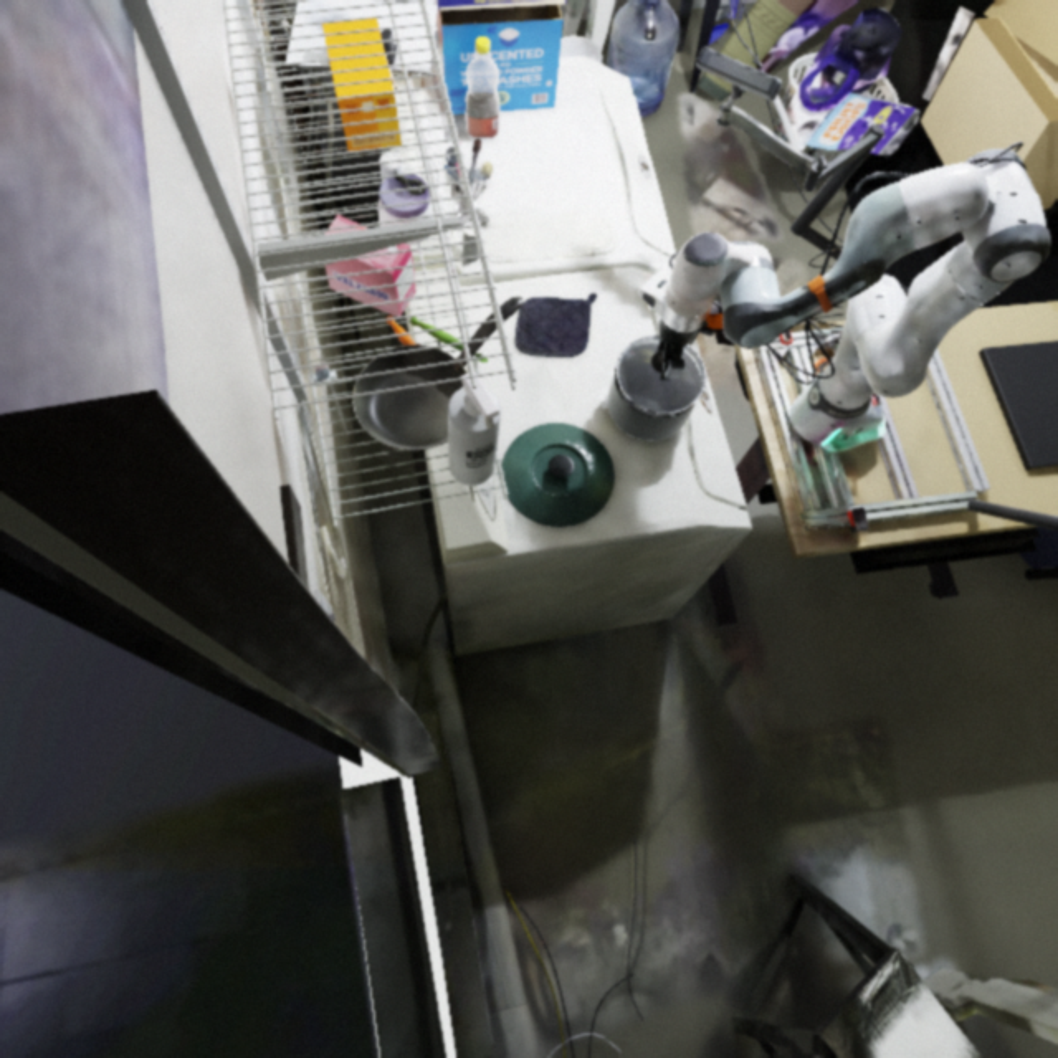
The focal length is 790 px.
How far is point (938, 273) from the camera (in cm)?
138.8
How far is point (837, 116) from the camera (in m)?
2.912
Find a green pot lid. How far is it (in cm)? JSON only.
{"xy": [557, 490], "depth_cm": 167.5}
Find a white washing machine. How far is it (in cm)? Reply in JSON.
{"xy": [655, 215], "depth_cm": 203.3}
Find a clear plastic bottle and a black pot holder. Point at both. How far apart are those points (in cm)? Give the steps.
Clear plastic bottle: pixel (483, 65), depth ≈ 184.3 cm
Black pot holder: pixel (551, 326), depth ≈ 182.5 cm
Gap across the image ≈ 63.3 cm
Depth gap = 184.3 - 182.5 = 1.8 cm
Distance = sqrt(gap across the image^2 + depth gap^2) = sqrt(63.3^2 + 1.8^2) = 63.3 cm
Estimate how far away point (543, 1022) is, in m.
2.119
